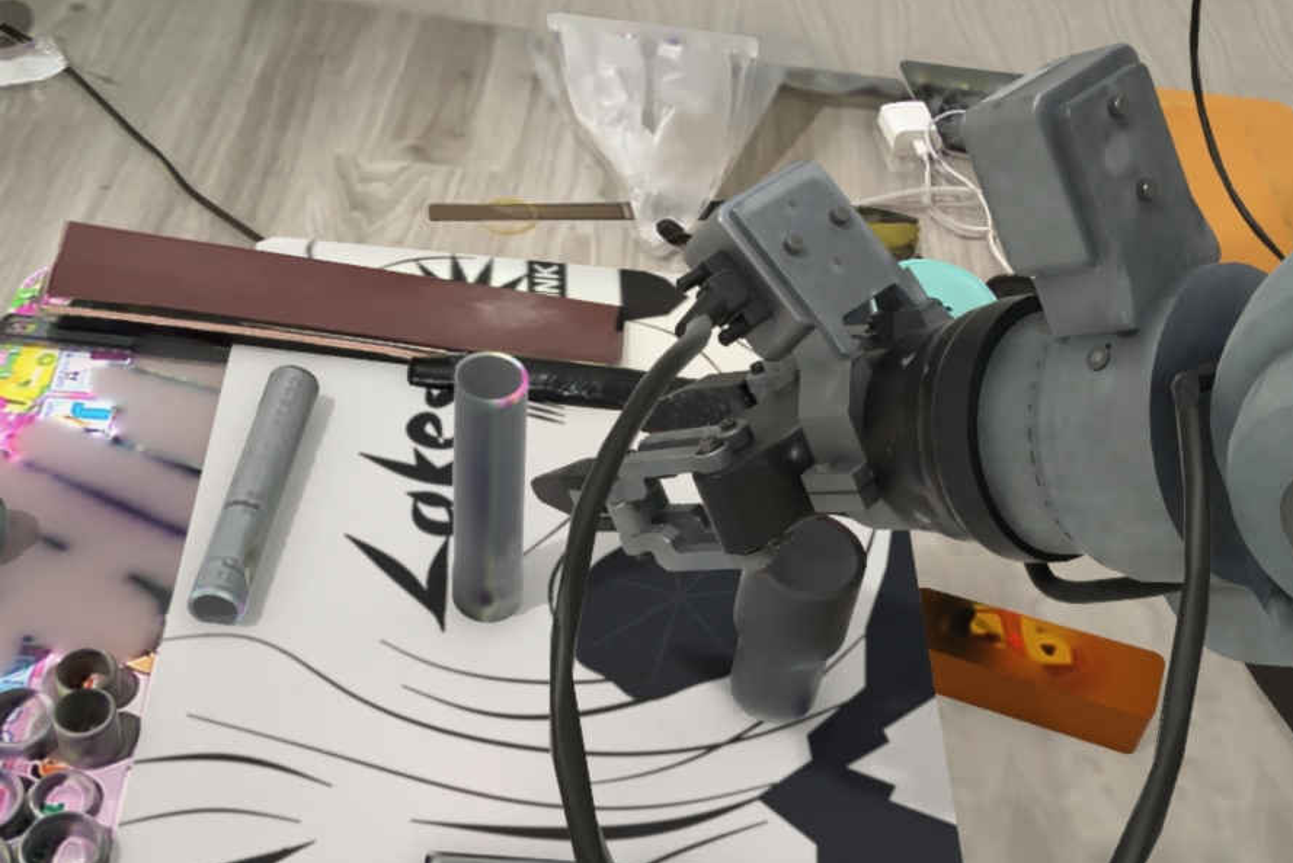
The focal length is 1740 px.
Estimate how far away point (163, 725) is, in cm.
62.6
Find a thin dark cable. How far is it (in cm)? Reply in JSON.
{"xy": [215, 211], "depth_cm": 129.9}
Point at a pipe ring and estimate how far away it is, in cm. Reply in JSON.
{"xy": [71, 667], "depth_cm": 63.2}
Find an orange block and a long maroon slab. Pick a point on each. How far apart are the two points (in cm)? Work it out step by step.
Orange block: pixel (1091, 700), depth ≈ 104.2 cm
Long maroon slab: pixel (432, 319), depth ≈ 79.2 cm
Offset in the image plane ≈ 41.1 cm
Depth offset = 104.2 - 79.2 = 25.0 cm
Distance = √(offset in the image plane² + depth offset²) = √(41.1² + 25.0²) = 48.1 cm
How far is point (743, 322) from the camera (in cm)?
46.0
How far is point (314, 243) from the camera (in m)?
0.834
